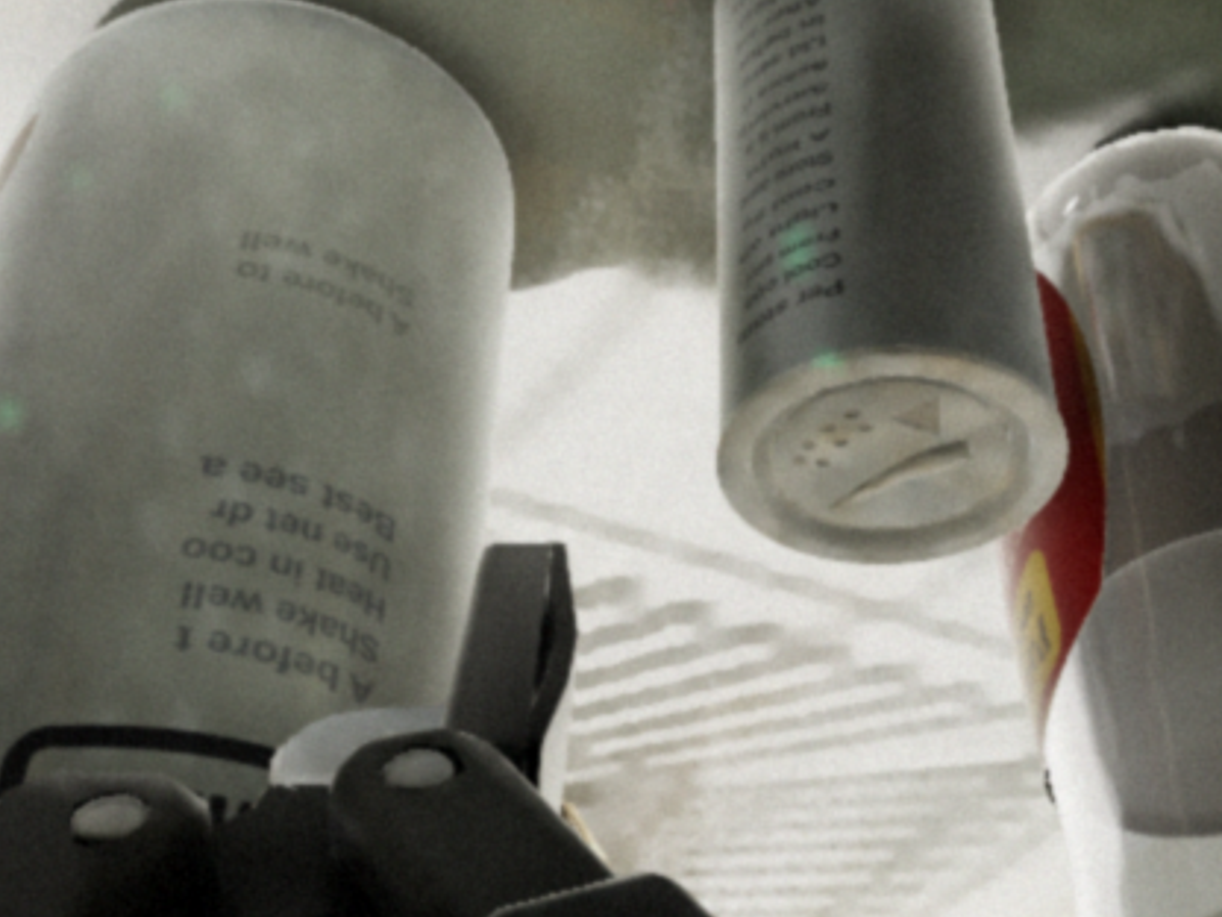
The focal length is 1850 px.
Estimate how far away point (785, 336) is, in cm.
21.3
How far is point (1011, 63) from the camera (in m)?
0.284
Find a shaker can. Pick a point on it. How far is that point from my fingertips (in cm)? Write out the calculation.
Where the fingertips would meet: at (927, 621), depth: about 16.8 cm
Shaker can: at (847, 39), depth: about 24.0 cm
Ahead = object depth - fingertip depth = 24.0 - 16.8 = 7.2 cm
Right of the fingertips: about 0.2 cm
Down from the fingertips: about -6.9 cm
Distance = sqrt(ahead^2 + right^2 + down^2) = sqrt(7.2^2 + 0.2^2 + (-6.9)^2) = 10.0 cm
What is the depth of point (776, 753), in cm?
44.9
